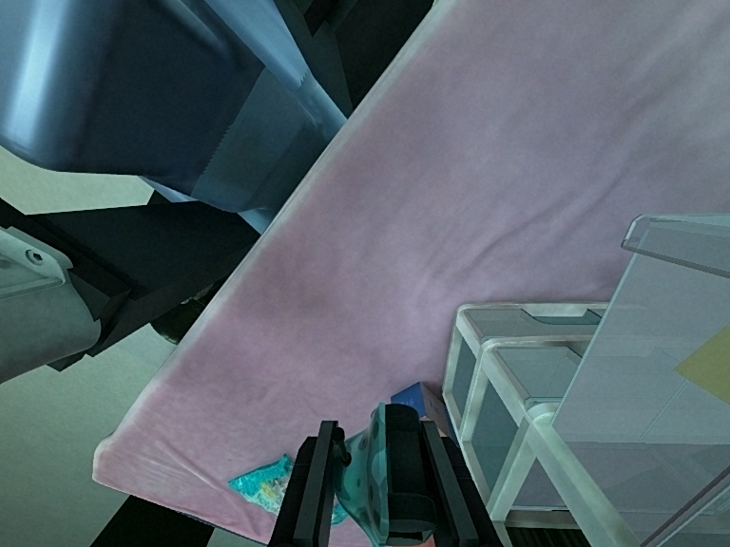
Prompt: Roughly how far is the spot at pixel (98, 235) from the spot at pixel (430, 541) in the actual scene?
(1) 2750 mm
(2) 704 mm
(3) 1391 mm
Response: 2

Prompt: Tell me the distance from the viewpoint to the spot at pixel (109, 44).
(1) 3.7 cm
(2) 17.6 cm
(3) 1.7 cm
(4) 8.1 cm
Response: 2

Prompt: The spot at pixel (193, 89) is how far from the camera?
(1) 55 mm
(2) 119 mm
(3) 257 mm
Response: 3

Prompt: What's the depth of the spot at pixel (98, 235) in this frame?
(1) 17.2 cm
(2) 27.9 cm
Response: 2

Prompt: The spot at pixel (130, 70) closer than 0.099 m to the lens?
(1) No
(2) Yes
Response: 1

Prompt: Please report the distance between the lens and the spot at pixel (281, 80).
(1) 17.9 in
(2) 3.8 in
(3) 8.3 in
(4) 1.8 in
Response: 1

